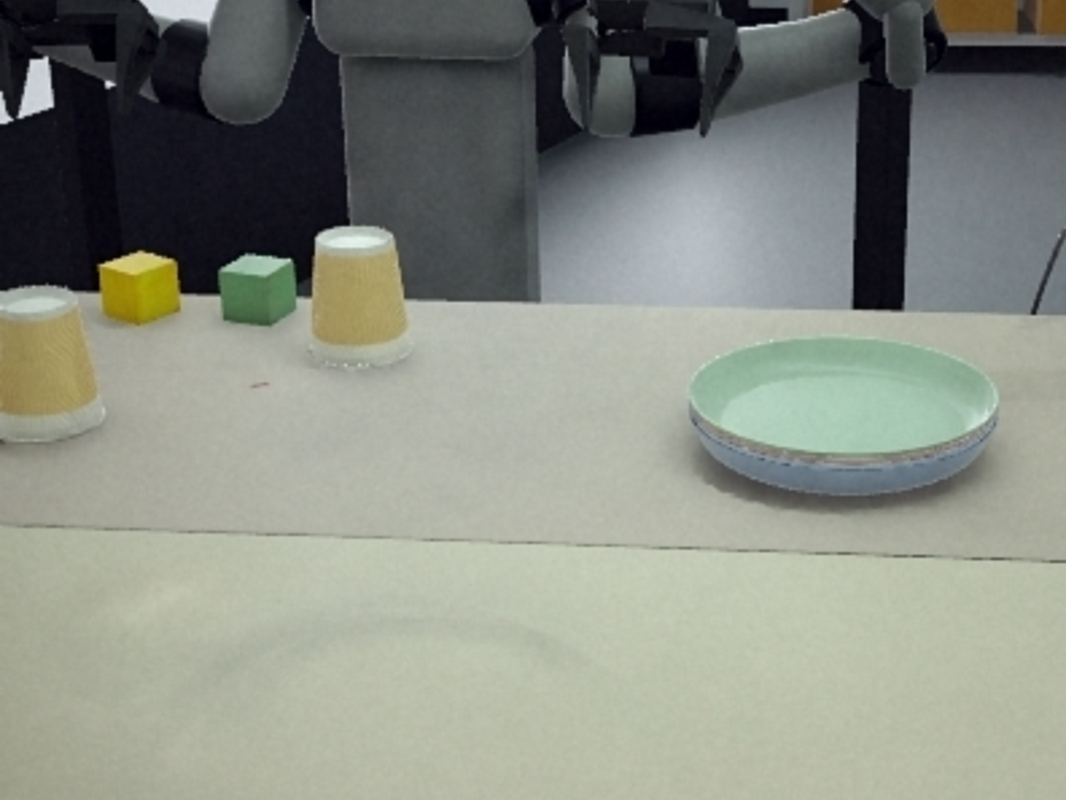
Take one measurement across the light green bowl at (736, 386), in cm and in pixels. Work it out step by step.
True size ~ 19.0 cm
Edges: (689, 397), (998, 397)
Size in the image = 998 - 689 = 309 px
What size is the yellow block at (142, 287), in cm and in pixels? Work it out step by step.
True size ~ 5.2 cm
Edges: (102, 292), (177, 284)
Size in the image = sqrt((177 - 102)**2 + (292 - 284)**2) = 75 px
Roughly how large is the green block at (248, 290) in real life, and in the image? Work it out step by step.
True size ~ 5.3 cm
Edges: (220, 290), (295, 290)
Size in the image = 295 - 220 = 75 px
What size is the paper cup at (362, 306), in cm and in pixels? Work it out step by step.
True size ~ 9.9 cm
Edges: (362, 226), (362, 368)
Size in the image = 368 - 226 = 142 px
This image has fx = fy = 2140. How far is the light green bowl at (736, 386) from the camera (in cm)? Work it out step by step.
Distance = focal length * true size / size in the image = 2140 * 19.0 / 309 = 131.6 cm
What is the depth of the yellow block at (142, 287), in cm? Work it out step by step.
Distance = focal length * true size / size in the image = 2140 * 5.2 / 75 = 148.4 cm
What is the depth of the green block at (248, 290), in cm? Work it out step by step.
Distance = focal length * true size / size in the image = 2140 * 5.3 / 75 = 151.2 cm
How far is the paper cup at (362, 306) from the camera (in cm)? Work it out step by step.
Distance = focal length * true size / size in the image = 2140 * 9.9 / 142 = 149.2 cm
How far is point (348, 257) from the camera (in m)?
1.416
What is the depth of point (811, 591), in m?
1.138
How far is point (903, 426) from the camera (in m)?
1.305
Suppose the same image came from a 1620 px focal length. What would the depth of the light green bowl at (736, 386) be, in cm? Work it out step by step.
Distance = focal length * true size / size in the image = 1620 * 19.0 / 309 = 99.6 cm
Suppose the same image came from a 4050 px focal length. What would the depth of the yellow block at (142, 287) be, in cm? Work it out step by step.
Distance = focal length * true size / size in the image = 4050 * 5.2 / 75 = 280.8 cm
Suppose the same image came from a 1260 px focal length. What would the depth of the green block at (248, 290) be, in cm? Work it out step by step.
Distance = focal length * true size / size in the image = 1260 * 5.3 / 75 = 89.0 cm
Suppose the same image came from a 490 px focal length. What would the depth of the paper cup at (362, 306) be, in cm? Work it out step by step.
Distance = focal length * true size / size in the image = 490 * 9.9 / 142 = 34.2 cm
